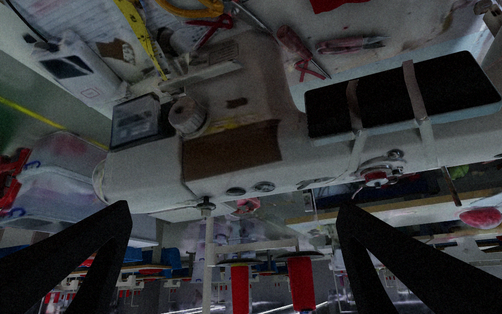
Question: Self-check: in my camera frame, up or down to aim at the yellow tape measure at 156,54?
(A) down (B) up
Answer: B

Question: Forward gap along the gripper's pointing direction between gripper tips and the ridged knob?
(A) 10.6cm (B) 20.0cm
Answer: B

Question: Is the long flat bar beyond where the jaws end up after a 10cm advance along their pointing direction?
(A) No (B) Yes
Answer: B

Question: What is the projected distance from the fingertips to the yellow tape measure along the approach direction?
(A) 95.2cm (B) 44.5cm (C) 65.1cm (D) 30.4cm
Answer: D

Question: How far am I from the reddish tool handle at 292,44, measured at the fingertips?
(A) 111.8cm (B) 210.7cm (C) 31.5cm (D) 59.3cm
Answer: C

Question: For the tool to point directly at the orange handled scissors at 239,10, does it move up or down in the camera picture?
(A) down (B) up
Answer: B

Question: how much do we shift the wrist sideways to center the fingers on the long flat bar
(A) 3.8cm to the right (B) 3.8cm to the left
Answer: B

